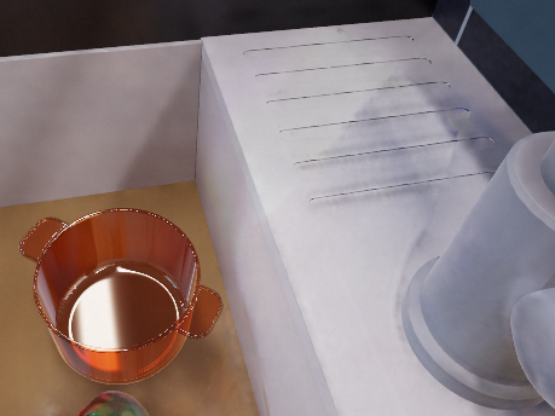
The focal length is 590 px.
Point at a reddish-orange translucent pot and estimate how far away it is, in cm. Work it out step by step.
Location: (114, 308)
Edge pixels: (81, 217), (163, 367)
Size in the image = sqrt((163 - 81)**2 + (367 - 217)**2) = 171 px
True size ~ 7.7 cm
Distance from the camera = focal length * true size / size in the image = 590 * 7.7 / 171 = 26.6 cm
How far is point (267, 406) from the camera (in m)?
0.24
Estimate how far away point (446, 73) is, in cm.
27.6
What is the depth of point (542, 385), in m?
0.13
